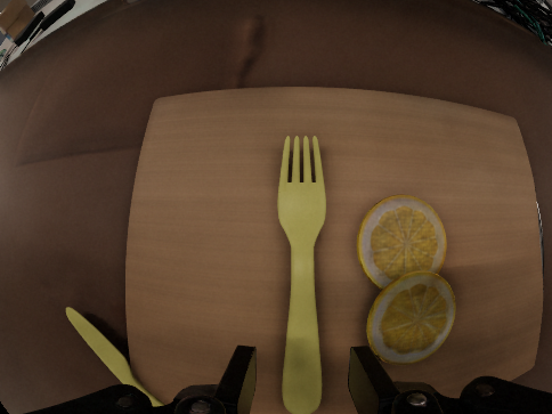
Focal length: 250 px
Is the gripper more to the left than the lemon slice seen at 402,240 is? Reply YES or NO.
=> YES
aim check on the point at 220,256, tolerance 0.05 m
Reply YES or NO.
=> NO
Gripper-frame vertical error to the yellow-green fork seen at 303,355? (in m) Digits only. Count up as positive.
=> -0.01
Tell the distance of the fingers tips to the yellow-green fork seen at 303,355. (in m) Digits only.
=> 0.04
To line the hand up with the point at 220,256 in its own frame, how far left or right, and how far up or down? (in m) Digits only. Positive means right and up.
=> (-0.05, +0.04)
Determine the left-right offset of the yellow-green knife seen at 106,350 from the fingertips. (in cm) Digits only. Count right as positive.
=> -14
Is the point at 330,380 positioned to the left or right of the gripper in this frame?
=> right
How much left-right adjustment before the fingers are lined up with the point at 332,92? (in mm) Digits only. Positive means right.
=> +23
